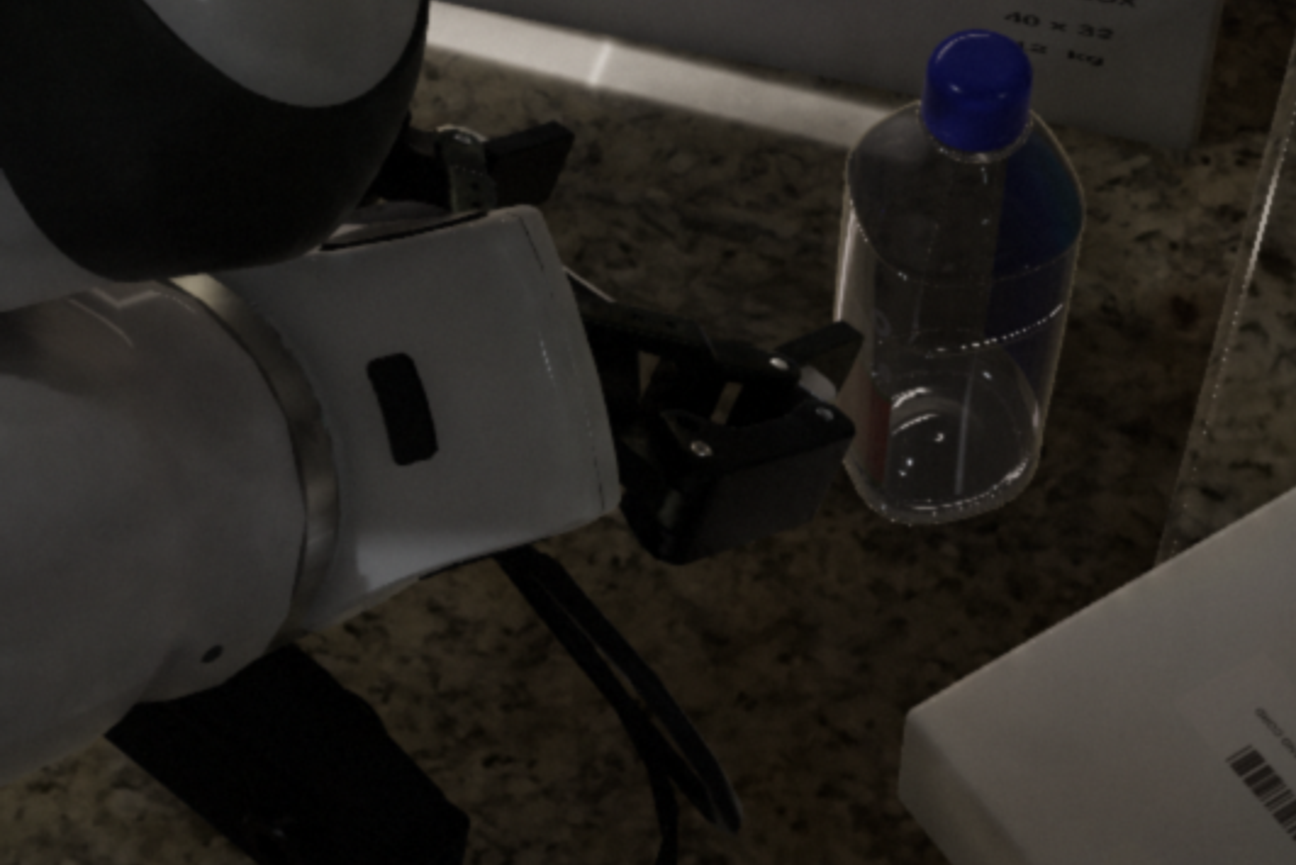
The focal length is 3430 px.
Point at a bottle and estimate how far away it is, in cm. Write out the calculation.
Location: (975, 283)
Endpoints: (836, 305), (1064, 325)
Span in pixels = √((1064 − 836)² + (325 − 305)²) = 229 px
Physical span ≈ 6.9 cm
Distance from the camera = focal length × physical span / span in pixels = 3430 × 6.9 / 229 = 103.3 cm
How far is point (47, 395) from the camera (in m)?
0.61
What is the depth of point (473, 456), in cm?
65.8
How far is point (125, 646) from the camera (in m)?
0.62
